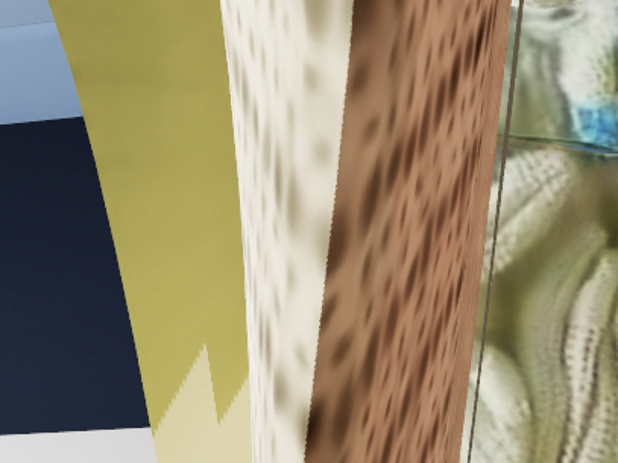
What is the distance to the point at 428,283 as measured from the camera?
0.427 ft

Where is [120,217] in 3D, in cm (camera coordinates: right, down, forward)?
(-3.3, -0.2, 20.9)

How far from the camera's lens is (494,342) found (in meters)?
0.885

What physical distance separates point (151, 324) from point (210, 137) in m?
0.035

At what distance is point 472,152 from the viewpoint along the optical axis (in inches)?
5.84

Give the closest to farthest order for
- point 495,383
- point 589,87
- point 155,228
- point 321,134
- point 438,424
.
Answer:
point 321,134 → point 438,424 → point 155,228 → point 495,383 → point 589,87

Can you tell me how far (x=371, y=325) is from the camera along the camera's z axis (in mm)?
100

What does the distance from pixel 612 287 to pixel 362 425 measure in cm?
81.1

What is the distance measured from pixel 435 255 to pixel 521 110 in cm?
85.8

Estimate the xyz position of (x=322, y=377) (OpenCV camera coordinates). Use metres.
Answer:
(0.001, 0.011, 0.089)

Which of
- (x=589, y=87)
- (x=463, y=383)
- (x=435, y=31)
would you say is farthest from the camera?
(x=589, y=87)

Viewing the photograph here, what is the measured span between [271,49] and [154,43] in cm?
11.4

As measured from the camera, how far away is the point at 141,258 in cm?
21.0

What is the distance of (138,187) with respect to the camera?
0.211m

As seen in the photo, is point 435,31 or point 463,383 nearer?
point 435,31

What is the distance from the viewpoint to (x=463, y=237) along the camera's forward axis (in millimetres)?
154

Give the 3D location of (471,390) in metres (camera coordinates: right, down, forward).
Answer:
(0.119, 0.117, 0.871)

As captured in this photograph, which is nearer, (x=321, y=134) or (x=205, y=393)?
(x=321, y=134)

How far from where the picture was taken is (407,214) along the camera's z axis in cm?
10.9

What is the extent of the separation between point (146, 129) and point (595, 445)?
65.4cm

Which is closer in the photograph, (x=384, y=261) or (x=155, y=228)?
(x=384, y=261)

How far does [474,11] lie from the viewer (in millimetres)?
127

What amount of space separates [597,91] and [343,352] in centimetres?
88.0
